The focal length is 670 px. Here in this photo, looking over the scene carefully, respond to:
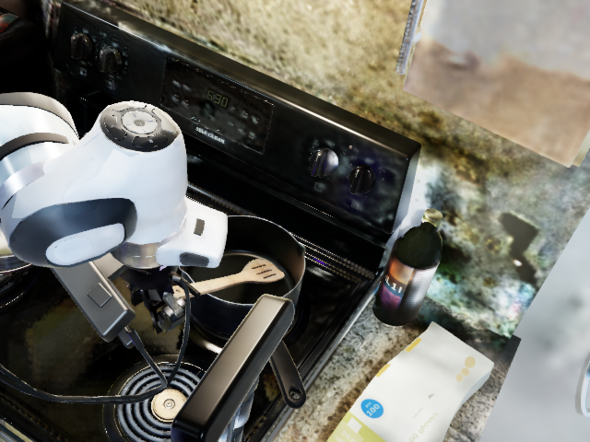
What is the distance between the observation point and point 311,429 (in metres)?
1.069

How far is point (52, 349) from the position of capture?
41.19 inches

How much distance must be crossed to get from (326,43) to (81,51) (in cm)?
49.2

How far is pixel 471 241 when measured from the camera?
1.188 m

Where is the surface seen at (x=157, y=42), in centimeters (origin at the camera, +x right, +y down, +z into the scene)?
(-25.2, -32.6, 121.5)

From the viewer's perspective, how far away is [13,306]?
1.096 m

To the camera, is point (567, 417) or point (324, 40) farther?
point (567, 417)

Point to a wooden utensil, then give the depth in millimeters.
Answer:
(211, 285), 1046 millimeters

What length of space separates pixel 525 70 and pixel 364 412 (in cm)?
61.5

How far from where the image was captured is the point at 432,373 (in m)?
1.116

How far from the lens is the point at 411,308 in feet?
3.971

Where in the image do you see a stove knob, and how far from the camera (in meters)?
(360,173), 1.085 meters

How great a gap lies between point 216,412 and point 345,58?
0.746 meters

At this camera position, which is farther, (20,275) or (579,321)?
(579,321)

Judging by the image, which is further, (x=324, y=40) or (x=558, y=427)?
(x=558, y=427)

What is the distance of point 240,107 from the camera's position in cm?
118.0

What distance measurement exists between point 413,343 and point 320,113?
0.429 metres

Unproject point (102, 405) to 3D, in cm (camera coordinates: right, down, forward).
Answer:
(-28.5, 27.4, 98.9)

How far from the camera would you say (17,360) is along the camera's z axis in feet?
3.357
